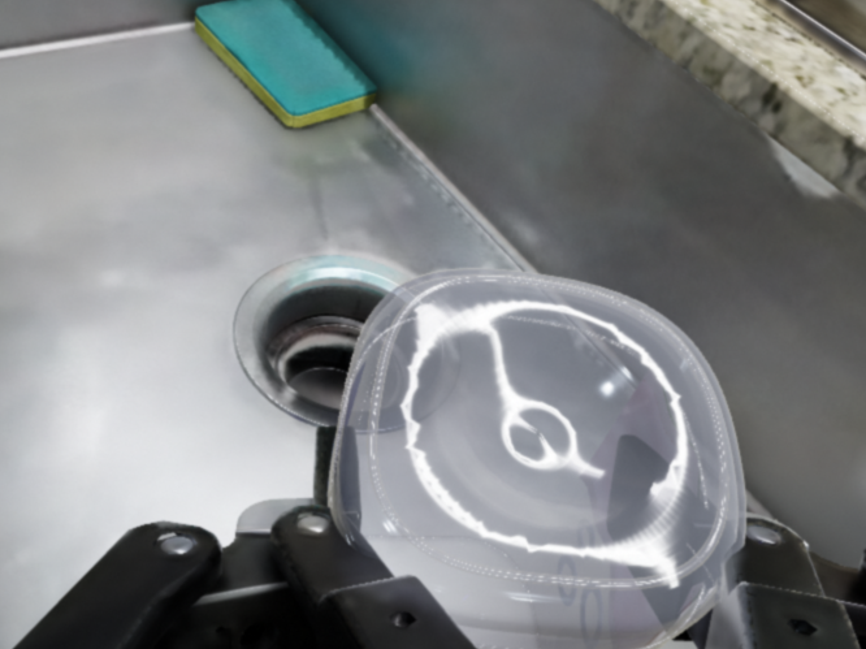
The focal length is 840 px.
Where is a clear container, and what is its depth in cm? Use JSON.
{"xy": [527, 489], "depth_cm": 12.0}
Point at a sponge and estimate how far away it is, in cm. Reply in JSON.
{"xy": [278, 61], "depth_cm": 52.9}
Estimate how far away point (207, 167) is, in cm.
47.7
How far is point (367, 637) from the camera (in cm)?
8.7
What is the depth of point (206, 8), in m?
0.550
